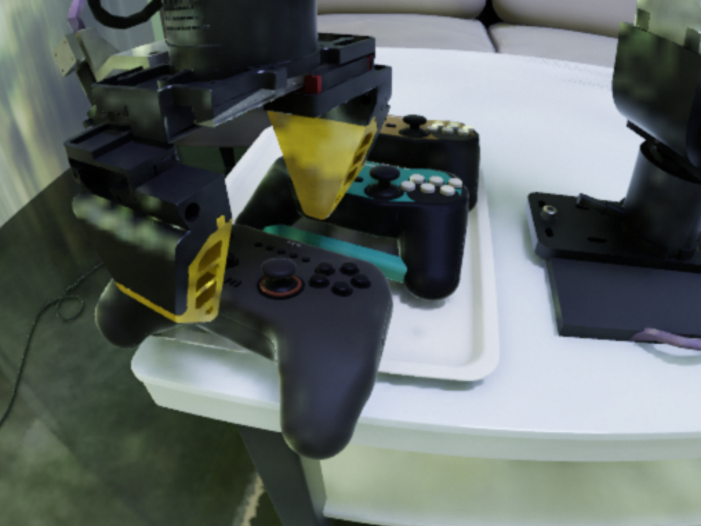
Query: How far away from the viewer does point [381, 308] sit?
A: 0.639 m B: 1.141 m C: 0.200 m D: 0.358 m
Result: C: 0.200 m
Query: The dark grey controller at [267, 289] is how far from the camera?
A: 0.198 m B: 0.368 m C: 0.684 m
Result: A: 0.198 m
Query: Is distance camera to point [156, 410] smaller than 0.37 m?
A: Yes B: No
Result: B: No
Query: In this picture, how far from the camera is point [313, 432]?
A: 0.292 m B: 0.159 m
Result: B: 0.159 m
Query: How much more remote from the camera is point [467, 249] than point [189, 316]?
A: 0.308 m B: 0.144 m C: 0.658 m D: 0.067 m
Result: B: 0.144 m
